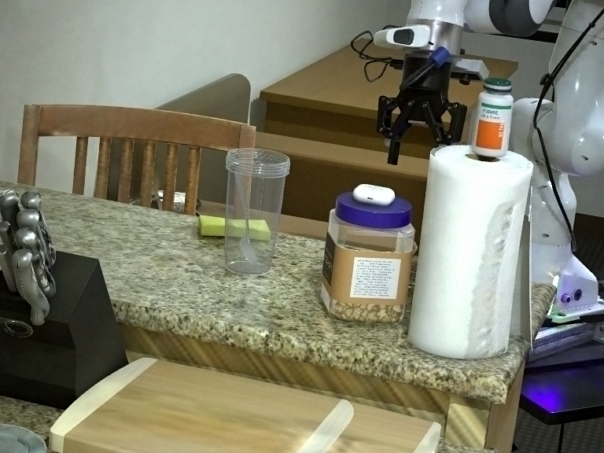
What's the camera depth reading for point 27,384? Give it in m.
2.24

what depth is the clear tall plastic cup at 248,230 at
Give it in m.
2.50

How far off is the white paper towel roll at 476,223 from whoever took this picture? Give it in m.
2.21

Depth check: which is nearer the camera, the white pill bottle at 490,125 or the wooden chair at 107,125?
white pill bottle

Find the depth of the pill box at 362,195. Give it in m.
2.36

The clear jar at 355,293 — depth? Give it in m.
2.35

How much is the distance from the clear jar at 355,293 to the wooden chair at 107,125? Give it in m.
1.03

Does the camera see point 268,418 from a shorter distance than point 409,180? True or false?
True.

